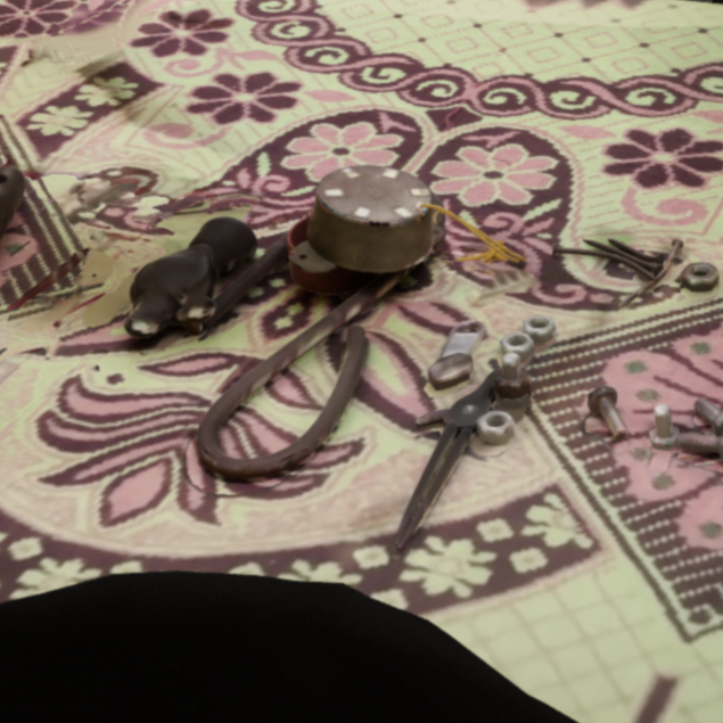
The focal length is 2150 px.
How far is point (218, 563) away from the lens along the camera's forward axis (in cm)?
76.1

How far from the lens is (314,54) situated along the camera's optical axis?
1.08 metres

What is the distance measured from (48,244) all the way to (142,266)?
52 mm

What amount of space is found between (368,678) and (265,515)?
0.41 m

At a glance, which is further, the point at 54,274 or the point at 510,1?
the point at 510,1

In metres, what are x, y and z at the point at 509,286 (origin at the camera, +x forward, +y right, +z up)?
(0.890, 0.061, 0.031)

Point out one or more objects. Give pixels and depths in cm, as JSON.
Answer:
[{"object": "black divider compass", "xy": [478, 403], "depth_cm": 81.5}, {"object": "grey motor", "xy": [389, 206], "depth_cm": 87.1}, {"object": "metal hardware", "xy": [445, 374], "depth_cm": 83.2}, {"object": "grey bolt", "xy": [691, 441], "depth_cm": 78.2}]

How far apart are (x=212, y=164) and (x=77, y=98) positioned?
0.11 metres

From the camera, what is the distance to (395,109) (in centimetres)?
102.7

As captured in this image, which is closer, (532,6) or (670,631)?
(670,631)

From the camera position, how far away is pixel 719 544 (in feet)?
2.43

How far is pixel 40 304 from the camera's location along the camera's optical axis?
36.04 inches

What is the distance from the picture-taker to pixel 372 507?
2.554 feet

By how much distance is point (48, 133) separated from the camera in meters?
1.04

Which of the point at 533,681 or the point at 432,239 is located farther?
the point at 432,239

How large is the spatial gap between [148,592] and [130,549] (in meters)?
0.37

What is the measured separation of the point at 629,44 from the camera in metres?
1.06

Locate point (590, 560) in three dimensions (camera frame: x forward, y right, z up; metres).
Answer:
(0.742, 0.079, -0.069)
